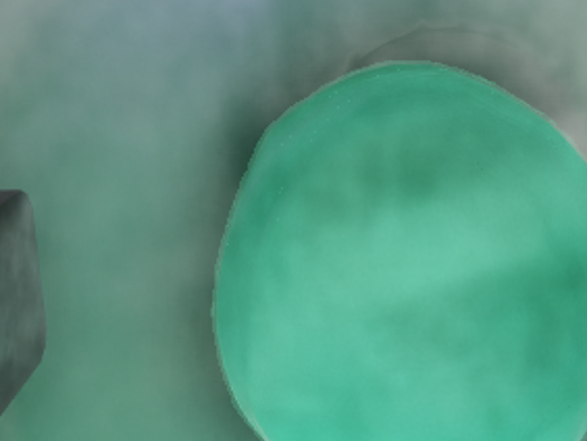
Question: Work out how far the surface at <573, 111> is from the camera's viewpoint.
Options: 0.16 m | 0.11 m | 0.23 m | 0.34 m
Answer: 0.16 m

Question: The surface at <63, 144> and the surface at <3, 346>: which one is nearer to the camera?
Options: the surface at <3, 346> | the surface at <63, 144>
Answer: the surface at <3, 346>

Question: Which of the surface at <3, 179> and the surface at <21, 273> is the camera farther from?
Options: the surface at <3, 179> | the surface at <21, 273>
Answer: the surface at <3, 179>

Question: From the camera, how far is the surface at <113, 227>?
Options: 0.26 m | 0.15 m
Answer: 0.15 m

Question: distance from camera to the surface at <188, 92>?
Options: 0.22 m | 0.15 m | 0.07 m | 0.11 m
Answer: 0.15 m

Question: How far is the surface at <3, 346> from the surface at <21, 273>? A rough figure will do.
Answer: 0.01 m

